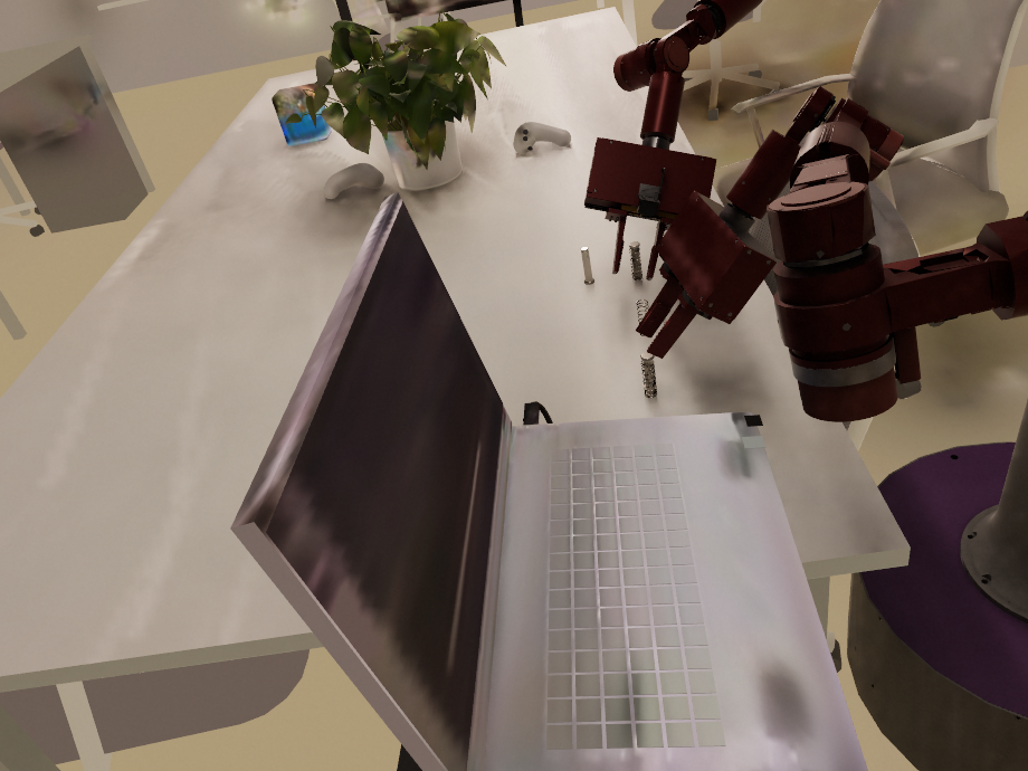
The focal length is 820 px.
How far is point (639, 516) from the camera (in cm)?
66.5
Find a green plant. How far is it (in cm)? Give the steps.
Pixel: (424, 136)
Edges: (328, 55), (473, 123)
Size in pixels = √((473 − 328)² + (123 − 55)²) = 160 px
Actual size ≈ 32.6 cm
Depth = focal length × actual size / size in pixels = 820 × 32.6 / 160 = 167.1 cm
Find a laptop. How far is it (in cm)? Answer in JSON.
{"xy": [393, 468], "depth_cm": 49.9}
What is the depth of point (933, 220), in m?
1.800
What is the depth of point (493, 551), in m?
0.628
